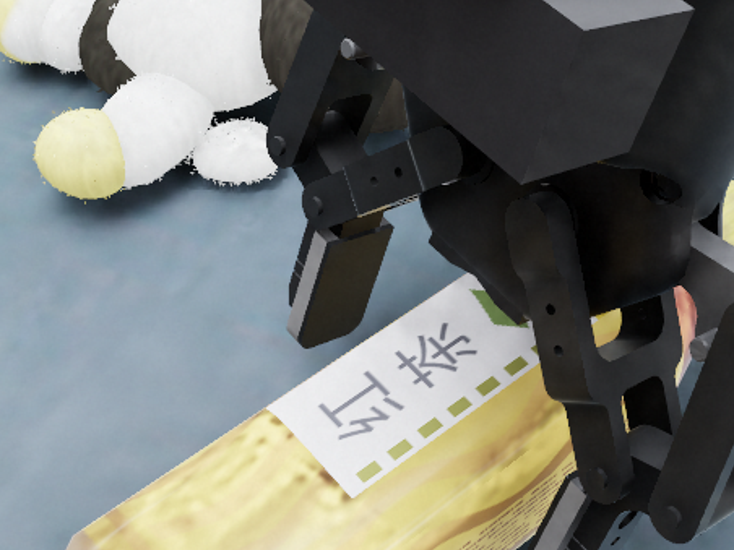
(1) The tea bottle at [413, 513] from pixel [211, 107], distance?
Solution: The distance of the tea bottle at [413, 513] from pixel [211, 107] is about 185 millimetres.
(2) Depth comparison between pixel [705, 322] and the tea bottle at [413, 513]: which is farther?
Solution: Seen from the camera, of pixel [705, 322] and the tea bottle at [413, 513] the further one is the tea bottle at [413, 513].
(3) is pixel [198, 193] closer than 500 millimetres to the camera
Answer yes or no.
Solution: yes
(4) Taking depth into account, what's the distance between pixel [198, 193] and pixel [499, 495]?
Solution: The 3D distance between pixel [198, 193] and pixel [499, 495] comes to 173 millimetres.
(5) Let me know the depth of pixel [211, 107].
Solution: Seen from the camera, pixel [211, 107] lies at a depth of 427 millimetres.
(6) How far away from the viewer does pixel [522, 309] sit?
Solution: From the lens, pixel [522, 309] is about 281 millimetres away.
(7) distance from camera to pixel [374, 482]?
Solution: Pixel [374, 482] lies at roughly 294 millimetres from the camera.
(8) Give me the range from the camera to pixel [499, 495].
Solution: The range from the camera to pixel [499, 495] is 301 millimetres.
